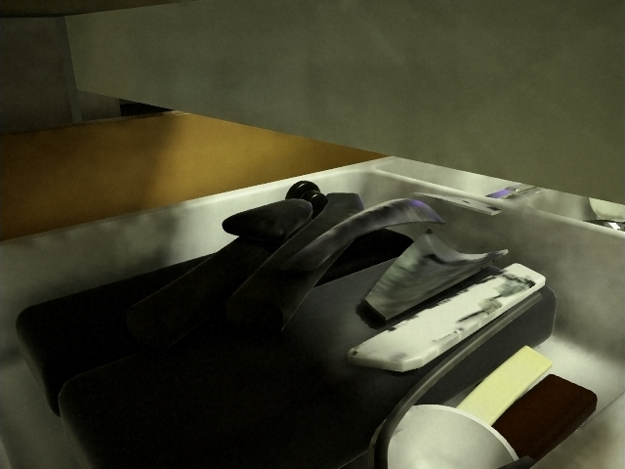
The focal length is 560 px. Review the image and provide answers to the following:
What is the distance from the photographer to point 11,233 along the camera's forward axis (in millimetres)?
238

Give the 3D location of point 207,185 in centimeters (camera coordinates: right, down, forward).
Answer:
(-5.4, -2.6, 29.0)

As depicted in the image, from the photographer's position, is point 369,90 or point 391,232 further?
point 391,232

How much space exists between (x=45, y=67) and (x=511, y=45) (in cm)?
24.5

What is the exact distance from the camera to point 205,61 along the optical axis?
159 mm

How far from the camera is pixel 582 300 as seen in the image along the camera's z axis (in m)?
0.212

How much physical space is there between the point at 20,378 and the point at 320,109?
0.151m

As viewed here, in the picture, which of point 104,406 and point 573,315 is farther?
point 573,315

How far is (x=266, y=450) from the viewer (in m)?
0.132

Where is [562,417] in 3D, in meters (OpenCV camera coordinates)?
(0.071, 0.052, 0.159)

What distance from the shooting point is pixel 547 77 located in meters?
0.081

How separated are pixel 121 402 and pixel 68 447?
3.4 centimetres

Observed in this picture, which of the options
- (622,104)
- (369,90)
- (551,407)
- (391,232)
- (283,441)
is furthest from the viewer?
(391,232)

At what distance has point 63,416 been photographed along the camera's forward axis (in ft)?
0.499

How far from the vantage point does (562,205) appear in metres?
0.256

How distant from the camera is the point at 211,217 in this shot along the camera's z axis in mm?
252

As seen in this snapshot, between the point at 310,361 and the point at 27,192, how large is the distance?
153mm
